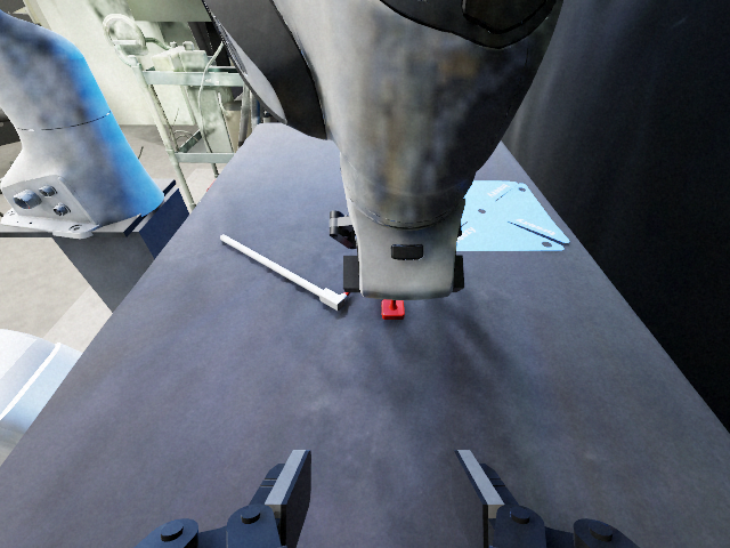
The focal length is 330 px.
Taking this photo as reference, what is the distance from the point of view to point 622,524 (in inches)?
9.05

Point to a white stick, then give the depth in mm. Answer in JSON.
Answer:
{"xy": [337, 303], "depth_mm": 375}

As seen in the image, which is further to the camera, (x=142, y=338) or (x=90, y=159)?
(x=90, y=159)

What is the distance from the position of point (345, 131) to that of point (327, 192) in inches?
18.14

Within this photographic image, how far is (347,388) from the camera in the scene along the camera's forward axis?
0.31 metres

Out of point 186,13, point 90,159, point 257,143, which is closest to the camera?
point 90,159

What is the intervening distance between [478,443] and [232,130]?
5.525ft

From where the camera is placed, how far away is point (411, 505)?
0.24 m

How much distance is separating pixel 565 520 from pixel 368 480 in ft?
0.47

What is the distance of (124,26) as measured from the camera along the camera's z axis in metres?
1.30

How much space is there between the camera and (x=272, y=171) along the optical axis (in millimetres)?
655

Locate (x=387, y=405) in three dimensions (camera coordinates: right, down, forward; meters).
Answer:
(0.020, 0.120, 0.298)

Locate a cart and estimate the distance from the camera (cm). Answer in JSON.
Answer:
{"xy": [156, 10], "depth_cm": 133.5}

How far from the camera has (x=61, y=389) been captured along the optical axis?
317 mm

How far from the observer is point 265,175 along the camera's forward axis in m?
0.64

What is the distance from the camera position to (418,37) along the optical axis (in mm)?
89

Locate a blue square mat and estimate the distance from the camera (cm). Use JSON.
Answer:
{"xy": [478, 196], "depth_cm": 57.1}

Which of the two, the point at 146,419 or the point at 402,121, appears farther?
the point at 146,419

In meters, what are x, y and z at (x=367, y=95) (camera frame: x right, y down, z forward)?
(0.001, -0.061, 0.112)

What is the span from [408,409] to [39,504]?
0.945ft
